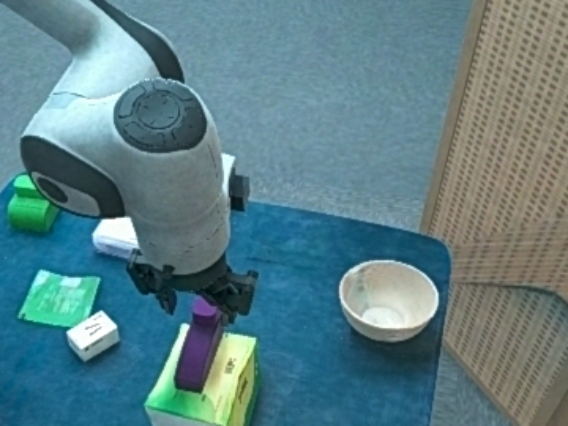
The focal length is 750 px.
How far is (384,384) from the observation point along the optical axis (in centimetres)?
95.8

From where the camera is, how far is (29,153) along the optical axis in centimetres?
60.3

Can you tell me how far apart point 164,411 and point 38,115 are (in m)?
0.375

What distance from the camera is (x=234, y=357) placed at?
880mm

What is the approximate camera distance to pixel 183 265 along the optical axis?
67.2 cm

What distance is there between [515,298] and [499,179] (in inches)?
10.00

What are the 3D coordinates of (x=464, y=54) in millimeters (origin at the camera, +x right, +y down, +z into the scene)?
(331, -303, 1588)

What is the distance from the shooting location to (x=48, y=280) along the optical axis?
1.045 meters

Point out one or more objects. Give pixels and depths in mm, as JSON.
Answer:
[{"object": "purple block", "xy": [196, 357], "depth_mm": 837}, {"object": "green packet", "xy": [44, 294], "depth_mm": 1025}, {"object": "beige bowl", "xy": [387, 287], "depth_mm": 1052}]

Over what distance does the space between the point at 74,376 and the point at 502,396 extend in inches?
45.52

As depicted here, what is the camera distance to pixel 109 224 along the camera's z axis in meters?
1.109

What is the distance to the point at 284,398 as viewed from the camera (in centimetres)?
93.0

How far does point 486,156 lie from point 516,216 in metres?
0.132

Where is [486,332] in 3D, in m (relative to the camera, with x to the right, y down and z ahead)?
(0.427, 0.268, 1.782)

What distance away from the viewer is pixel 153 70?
0.653 meters
